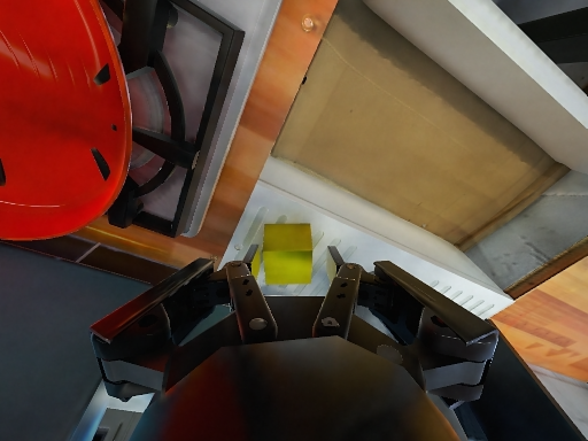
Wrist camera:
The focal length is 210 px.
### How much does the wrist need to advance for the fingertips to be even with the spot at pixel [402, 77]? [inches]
2.5 inches

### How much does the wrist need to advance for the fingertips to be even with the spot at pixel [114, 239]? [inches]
0.7 inches

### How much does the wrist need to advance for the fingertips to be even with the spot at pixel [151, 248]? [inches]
0.8 inches

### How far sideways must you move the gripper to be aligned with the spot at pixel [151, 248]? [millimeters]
132 millimeters left

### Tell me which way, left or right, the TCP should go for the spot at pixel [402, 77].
right

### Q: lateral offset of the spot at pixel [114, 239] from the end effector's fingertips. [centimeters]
16.1 centimeters left

